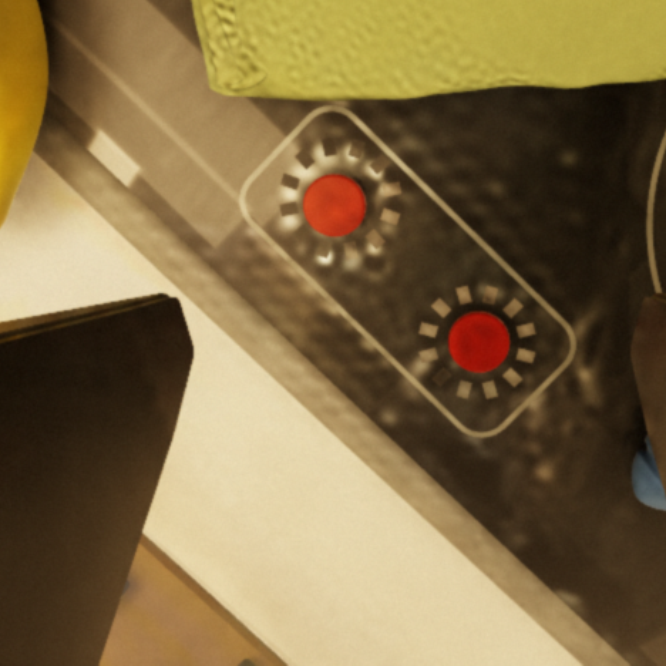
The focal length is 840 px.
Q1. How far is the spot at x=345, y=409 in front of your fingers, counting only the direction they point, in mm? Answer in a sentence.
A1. For the fingertips to be even with the spot at x=345, y=409, the arm must advance 22 millimeters.

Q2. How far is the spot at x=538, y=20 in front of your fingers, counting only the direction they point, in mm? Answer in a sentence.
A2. For the fingertips to be even with the spot at x=538, y=20, the arm must advance 57 millimeters.

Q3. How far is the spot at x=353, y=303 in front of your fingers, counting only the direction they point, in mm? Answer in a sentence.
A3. For the fingertips to be even with the spot at x=353, y=303, the arm must advance 34 millimeters.

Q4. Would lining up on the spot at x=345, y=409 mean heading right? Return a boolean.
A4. False

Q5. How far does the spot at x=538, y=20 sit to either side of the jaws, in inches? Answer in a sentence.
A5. In the left-right direction, the spot at x=538, y=20 is displaced from the claw by 0.8 inches to the right.

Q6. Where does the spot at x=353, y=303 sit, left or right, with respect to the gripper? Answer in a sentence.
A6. In this image, the spot at x=353, y=303 sits on the gripper's left.

